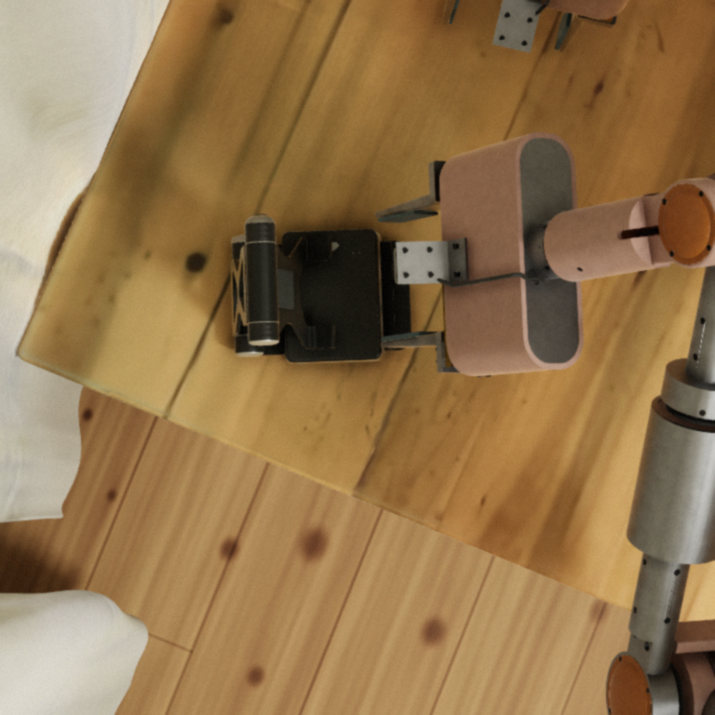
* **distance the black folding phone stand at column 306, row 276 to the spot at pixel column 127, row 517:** 0.63 m.
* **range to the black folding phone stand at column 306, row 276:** 1.63 m.
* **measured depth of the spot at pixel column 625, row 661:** 1.42 m.
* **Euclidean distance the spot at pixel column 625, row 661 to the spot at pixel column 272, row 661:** 0.81 m.
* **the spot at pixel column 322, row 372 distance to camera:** 1.65 m.
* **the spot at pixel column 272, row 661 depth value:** 2.18 m.
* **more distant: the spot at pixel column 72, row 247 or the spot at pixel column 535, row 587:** The spot at pixel column 535, row 587.
